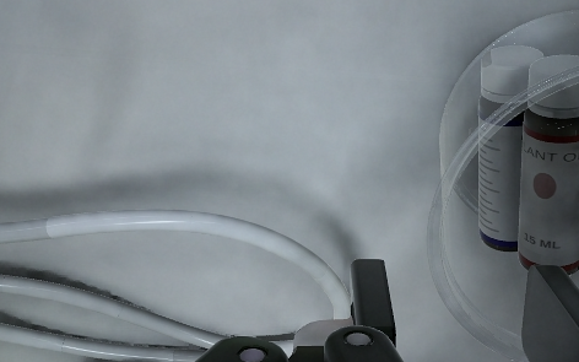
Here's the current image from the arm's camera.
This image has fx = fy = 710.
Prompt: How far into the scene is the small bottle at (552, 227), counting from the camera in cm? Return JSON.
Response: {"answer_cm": 24.8}

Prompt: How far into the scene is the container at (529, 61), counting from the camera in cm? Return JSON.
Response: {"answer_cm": 22.6}

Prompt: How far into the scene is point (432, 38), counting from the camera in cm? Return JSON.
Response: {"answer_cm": 26.7}

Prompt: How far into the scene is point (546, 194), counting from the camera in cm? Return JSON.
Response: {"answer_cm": 24.3}

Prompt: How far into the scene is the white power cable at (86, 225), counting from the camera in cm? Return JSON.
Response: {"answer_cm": 26.7}

